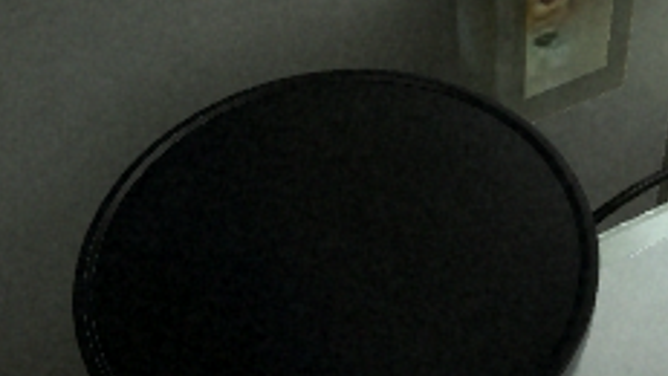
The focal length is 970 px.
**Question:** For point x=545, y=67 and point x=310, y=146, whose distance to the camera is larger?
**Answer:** That's point x=545, y=67.

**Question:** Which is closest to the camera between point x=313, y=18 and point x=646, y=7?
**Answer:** Point x=313, y=18 is closer.

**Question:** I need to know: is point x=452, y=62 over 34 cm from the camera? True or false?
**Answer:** True

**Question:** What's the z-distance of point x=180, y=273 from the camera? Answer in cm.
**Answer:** 31 cm.

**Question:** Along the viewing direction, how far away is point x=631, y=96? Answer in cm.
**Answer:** It's roughly 53 cm from the lens.

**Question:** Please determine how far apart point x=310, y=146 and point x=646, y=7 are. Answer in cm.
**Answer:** They're about 24 cm apart.

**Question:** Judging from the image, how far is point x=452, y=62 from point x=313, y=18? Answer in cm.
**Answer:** It comes to 8 cm.

